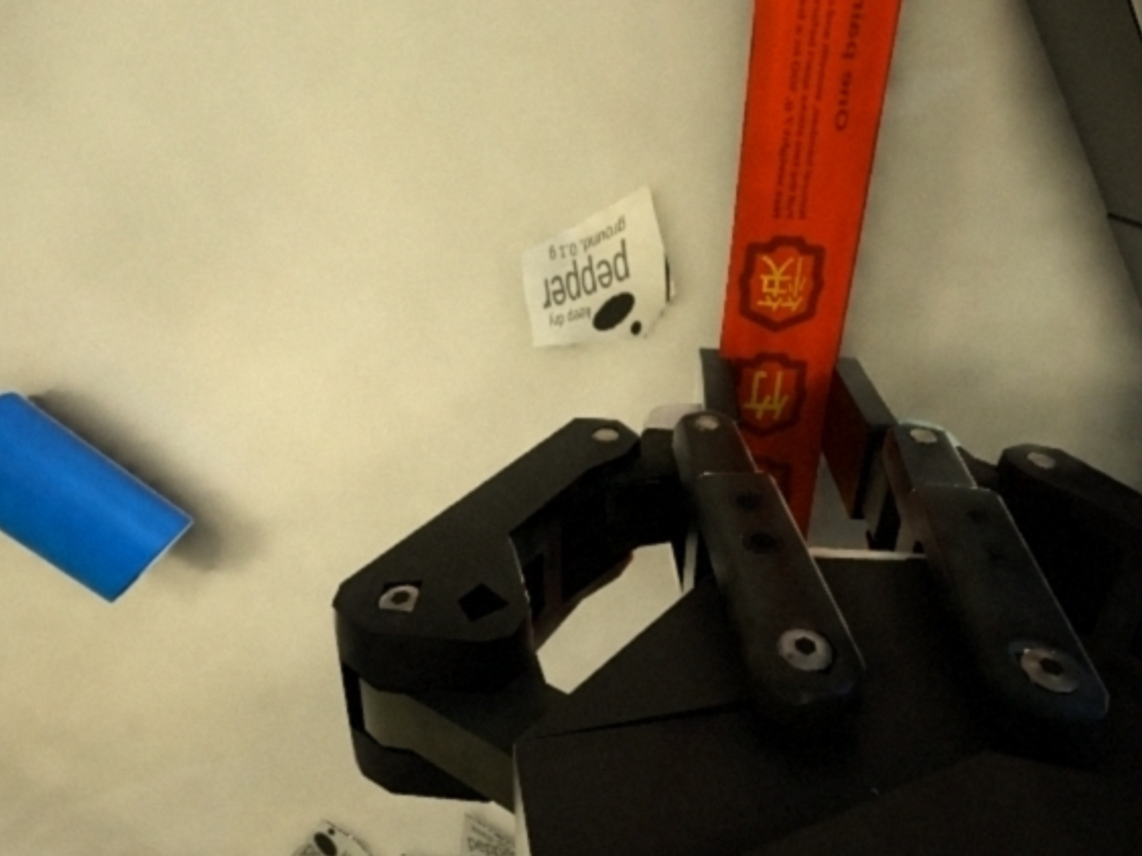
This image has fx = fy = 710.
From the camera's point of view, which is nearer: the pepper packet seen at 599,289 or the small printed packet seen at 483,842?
pepper packet
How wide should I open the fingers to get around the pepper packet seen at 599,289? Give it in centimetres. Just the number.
3.8
